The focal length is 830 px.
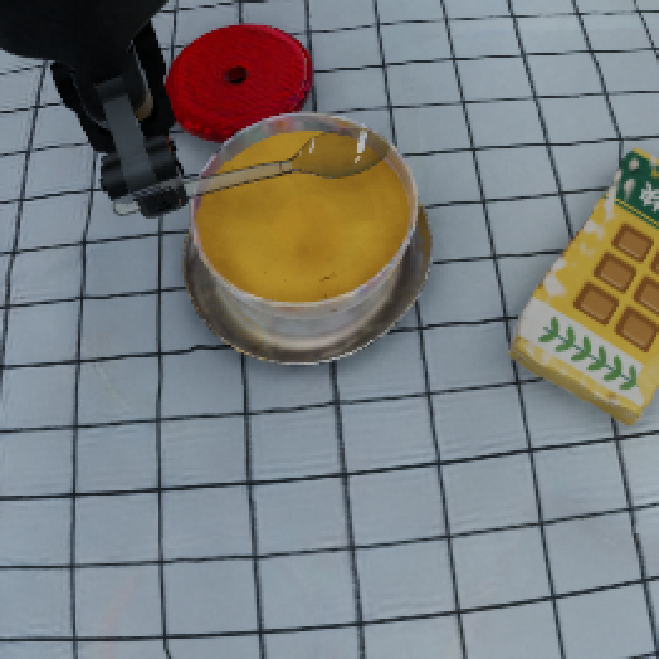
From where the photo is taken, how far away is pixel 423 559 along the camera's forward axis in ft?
1.293

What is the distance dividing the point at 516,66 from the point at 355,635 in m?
0.366

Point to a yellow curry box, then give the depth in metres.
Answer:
(637, 250), 0.432 metres

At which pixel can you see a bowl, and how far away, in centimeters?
(363, 290), 39.4 centimeters

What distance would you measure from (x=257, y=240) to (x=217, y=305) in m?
0.052

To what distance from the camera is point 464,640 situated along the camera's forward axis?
375mm

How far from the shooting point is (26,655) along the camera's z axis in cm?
38.6

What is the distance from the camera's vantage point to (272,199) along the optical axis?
1.413 ft

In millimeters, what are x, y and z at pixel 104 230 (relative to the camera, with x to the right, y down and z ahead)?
(-136, -58, 485)

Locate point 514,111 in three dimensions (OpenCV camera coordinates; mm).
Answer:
(116, -138, 503)

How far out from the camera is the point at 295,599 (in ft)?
1.283

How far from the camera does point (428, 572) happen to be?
0.391m

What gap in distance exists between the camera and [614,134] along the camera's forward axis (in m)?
0.491

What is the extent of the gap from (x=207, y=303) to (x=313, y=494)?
0.121 metres

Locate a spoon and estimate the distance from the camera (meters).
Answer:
(340, 162), 0.396 meters

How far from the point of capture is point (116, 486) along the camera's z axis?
16.56 inches
